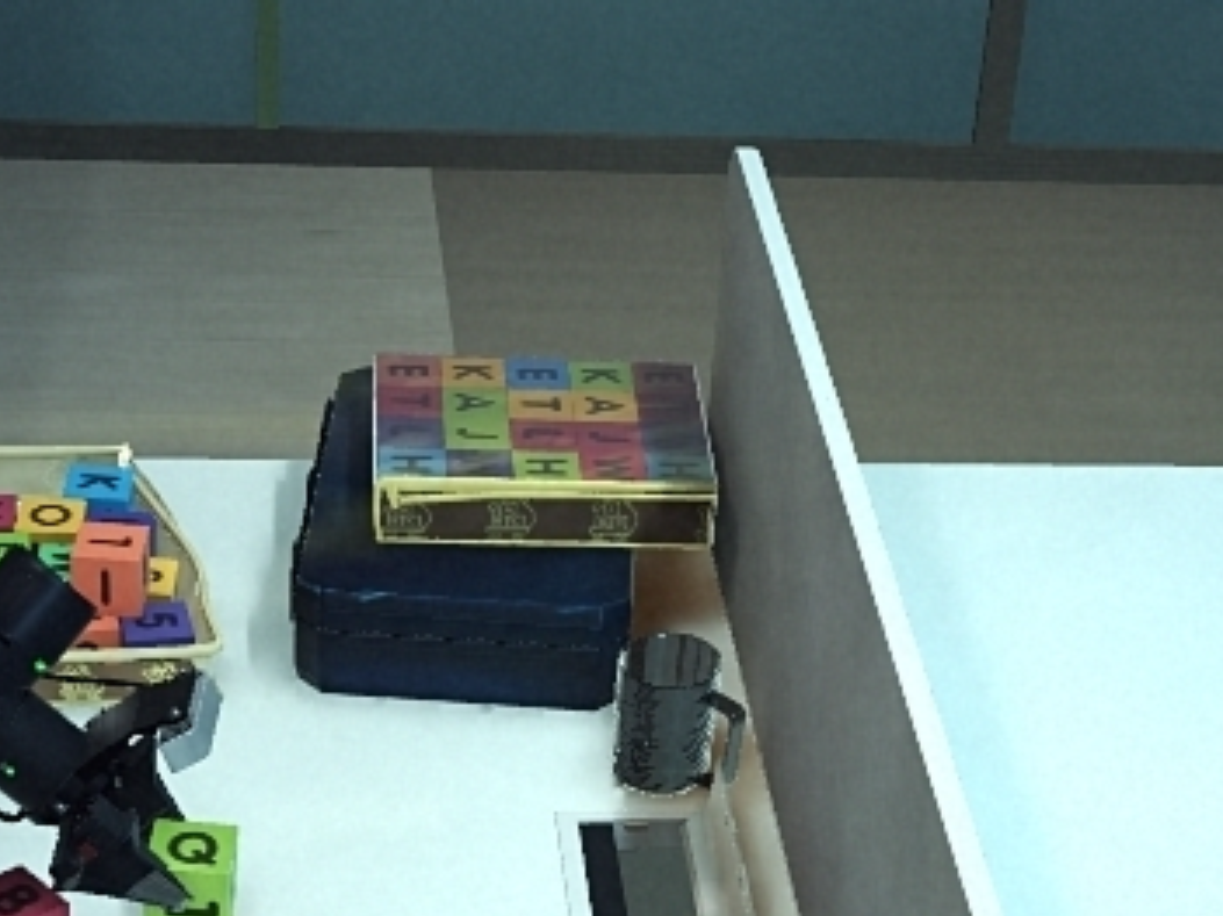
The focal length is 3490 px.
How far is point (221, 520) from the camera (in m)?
2.743
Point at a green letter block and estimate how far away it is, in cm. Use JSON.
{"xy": [210, 872], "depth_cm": 204.2}
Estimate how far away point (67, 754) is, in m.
2.007
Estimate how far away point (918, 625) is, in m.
2.714
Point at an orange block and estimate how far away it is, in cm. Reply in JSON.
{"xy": [120, 572], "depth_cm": 250.1}
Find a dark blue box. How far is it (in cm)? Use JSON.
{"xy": [566, 621], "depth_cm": 252.0}
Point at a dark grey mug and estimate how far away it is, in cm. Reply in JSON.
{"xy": [642, 754], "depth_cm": 246.5}
